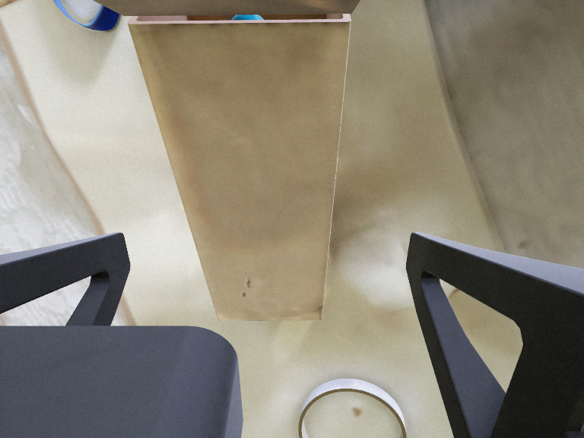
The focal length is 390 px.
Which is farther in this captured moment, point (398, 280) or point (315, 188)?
point (398, 280)

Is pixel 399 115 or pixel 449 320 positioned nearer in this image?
pixel 449 320

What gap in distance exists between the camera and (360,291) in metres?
0.28

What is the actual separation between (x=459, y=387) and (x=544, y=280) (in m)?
0.05

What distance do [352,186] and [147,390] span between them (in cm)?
23.1

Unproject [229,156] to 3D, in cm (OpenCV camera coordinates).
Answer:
(-2.3, -2.3, 14.1)

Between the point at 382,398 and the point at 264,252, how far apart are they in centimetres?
16.9

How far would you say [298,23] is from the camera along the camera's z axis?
0.352 feet

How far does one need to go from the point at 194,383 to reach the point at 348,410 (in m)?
0.29

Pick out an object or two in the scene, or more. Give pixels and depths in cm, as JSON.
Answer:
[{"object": "white tape roll", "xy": [376, 394], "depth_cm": 28.0}]

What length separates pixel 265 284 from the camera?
202mm

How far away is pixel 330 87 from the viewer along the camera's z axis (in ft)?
0.40

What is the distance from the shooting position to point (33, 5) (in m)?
0.27

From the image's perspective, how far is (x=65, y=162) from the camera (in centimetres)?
29.4

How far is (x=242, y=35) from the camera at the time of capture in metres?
0.11

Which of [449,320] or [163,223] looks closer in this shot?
[449,320]

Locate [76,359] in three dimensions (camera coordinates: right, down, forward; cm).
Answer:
(-2.5, 1.7, 4.5)

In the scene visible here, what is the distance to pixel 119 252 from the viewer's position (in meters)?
0.12
